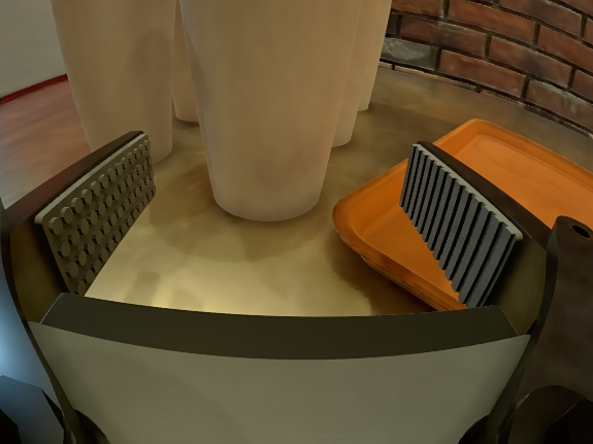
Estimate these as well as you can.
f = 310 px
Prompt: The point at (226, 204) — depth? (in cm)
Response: 14.9 cm.

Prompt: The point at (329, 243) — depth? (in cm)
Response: 14.0 cm.

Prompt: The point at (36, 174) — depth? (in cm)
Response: 17.2 cm.

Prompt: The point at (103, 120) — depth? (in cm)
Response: 15.2 cm.

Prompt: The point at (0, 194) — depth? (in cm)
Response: 14.9 cm.

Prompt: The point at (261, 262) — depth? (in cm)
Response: 12.7 cm.

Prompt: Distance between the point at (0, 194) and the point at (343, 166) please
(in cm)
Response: 25.1 cm.

